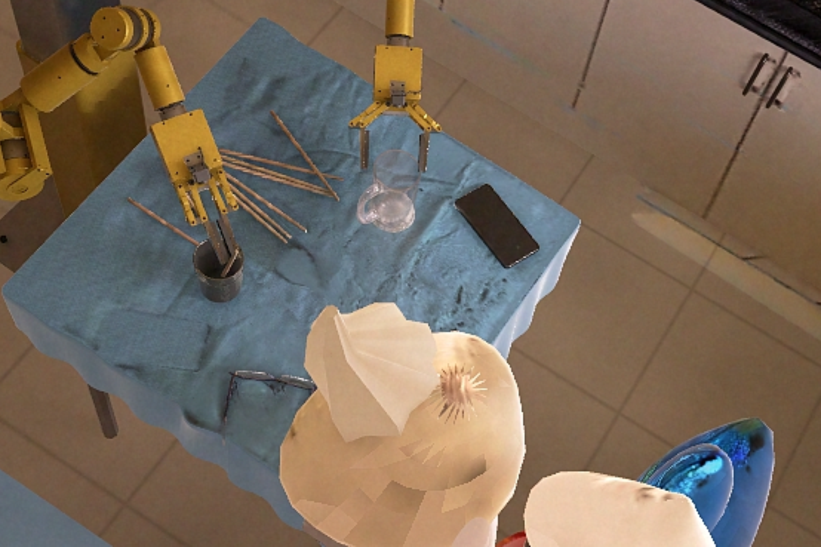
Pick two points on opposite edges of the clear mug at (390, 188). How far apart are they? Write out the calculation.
Physical size ≈ 8.3 cm
Opposite edges: (372, 183), (416, 197)
Size in the image = sqrt((416 - 372)^2 + (197 - 183)^2) = 46 px
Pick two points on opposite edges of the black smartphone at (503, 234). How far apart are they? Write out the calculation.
Physical size ≈ 16.4 cm
Opposite edges: (469, 192), (523, 259)
Size in the image = sqrt((523 - 469)^2 + (259 - 192)^2) = 86 px
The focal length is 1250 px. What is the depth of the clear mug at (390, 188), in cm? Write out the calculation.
Depth = focal length * physical size / size in the image = 1250 * 8.3 / 46 = 225.5 cm
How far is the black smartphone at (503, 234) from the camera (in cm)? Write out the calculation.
Depth = focal length * physical size / size in the image = 1250 * 16.4 / 86 = 238.4 cm
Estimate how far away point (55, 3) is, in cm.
211.4
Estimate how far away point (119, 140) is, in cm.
255.0
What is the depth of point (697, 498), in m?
2.103
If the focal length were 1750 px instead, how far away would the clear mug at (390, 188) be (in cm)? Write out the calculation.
Depth = focal length * physical size / size in the image = 1750 * 8.3 / 46 = 315.8 cm
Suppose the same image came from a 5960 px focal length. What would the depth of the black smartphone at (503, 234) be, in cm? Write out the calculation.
Depth = focal length * physical size / size in the image = 5960 * 16.4 / 86 = 1136.6 cm
